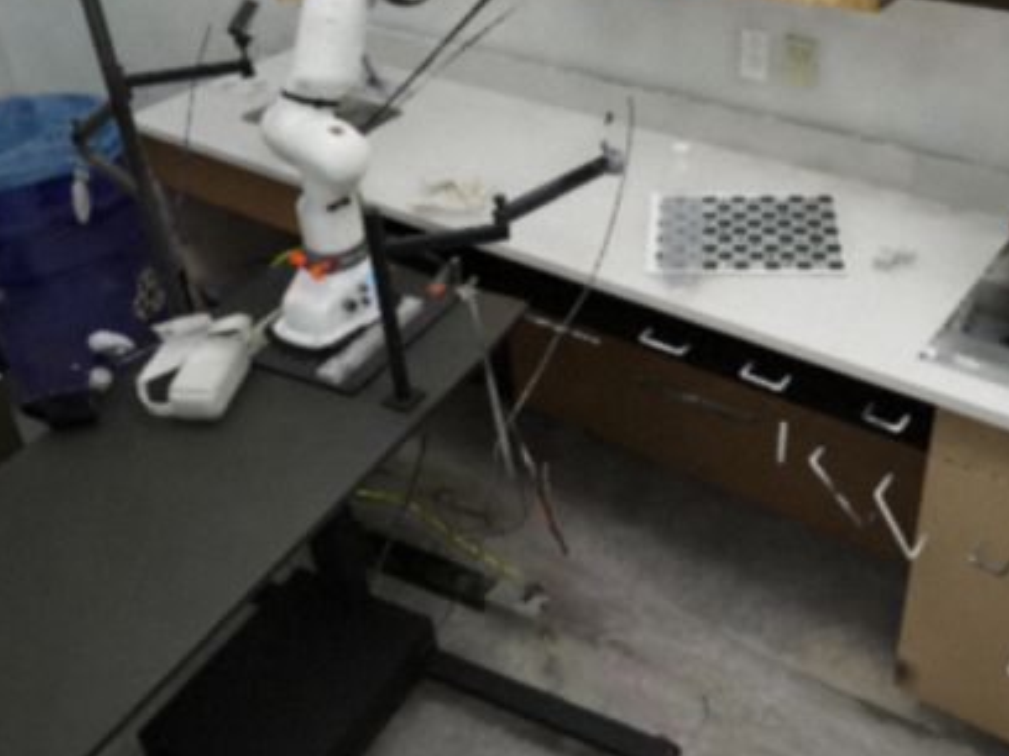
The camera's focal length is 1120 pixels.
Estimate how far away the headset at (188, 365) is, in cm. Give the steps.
Actual size ≈ 16.8 cm
Edges: (148, 363), (249, 368)
Apparent size = √((249 − 148)² + (368 − 363)²) = 101 px
Distance = focal length × actual size ÷ apparent size = 1120 × 16.8 ÷ 101 = 186.3 cm
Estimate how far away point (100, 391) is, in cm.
198.3
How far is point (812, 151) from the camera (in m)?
2.471
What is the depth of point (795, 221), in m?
2.271
